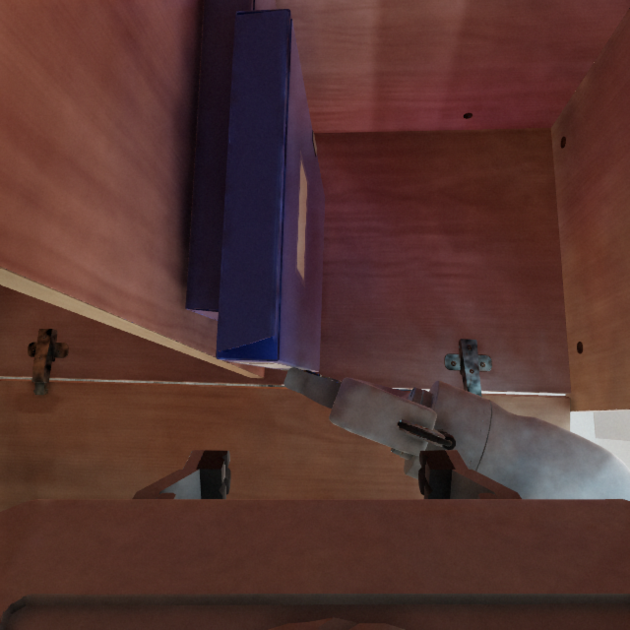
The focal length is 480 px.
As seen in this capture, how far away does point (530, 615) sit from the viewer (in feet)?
0.348

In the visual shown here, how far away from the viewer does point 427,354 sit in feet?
2.046

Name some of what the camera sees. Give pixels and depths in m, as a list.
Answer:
- blue file box (280, 133): 0.305 m

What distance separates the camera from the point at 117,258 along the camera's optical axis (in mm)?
253

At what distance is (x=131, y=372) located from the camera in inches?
25.84

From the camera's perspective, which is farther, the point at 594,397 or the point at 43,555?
the point at 594,397

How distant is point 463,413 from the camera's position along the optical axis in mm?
388

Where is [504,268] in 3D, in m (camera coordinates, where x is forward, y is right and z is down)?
(0.638, 0.254, -0.063)

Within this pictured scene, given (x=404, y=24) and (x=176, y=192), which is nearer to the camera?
(x=176, y=192)

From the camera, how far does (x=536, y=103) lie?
0.625 metres

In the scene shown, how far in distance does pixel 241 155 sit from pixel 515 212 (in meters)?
0.474

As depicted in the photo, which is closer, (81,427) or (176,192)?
(176,192)

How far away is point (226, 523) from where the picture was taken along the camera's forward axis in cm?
13.2

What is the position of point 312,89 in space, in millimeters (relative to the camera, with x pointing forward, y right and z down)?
(613, -3, -291)

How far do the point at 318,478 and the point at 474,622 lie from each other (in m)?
0.538

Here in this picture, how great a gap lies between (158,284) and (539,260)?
52.3cm

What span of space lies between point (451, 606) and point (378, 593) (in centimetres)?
1.7

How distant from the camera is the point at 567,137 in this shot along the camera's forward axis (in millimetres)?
620
